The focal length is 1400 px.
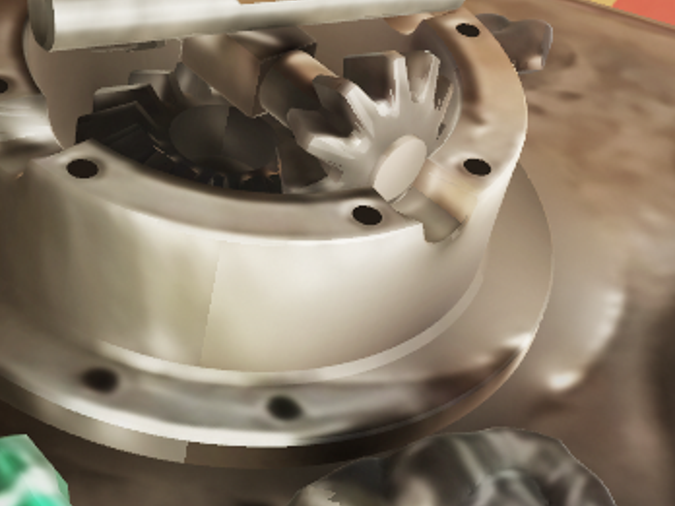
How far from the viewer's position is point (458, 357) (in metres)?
0.402

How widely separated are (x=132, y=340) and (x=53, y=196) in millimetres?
45

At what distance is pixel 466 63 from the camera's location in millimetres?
428

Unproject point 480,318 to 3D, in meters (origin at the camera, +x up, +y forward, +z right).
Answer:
(-0.020, 0.416, 0.042)

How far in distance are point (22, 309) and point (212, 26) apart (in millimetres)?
93

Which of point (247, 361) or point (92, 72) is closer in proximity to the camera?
point (247, 361)

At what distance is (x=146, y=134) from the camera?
16.37 inches

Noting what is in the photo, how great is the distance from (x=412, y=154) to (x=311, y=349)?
5.9 centimetres

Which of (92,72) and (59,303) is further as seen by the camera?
(92,72)

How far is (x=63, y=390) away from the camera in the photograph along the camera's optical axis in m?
0.364

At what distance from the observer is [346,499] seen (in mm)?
356

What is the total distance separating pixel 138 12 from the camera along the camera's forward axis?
36.9 centimetres

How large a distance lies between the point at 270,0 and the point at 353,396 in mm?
111

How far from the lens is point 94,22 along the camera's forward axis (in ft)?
1.195

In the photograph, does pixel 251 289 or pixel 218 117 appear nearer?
pixel 251 289

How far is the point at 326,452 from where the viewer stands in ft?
1.222

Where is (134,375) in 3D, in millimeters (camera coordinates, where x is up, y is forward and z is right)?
(-32, 373, -54)
